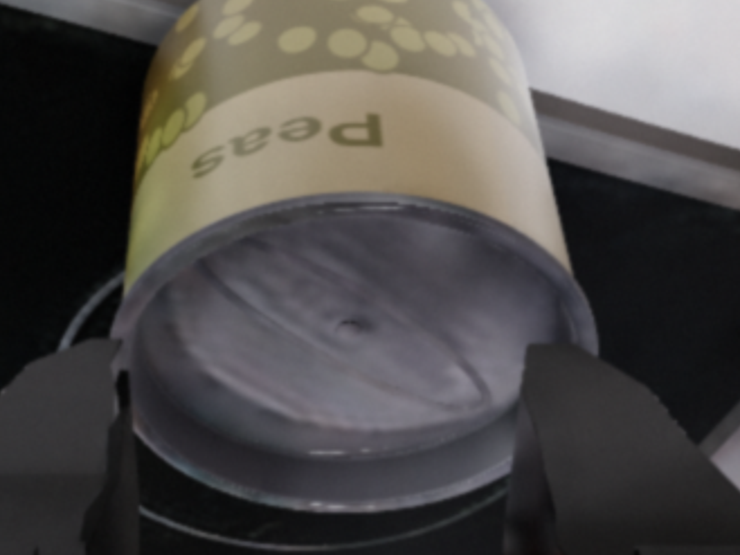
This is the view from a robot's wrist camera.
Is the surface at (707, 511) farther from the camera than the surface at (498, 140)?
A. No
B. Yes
A

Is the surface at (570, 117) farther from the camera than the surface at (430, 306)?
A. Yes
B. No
A

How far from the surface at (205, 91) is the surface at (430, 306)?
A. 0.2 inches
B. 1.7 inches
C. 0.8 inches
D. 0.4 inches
B

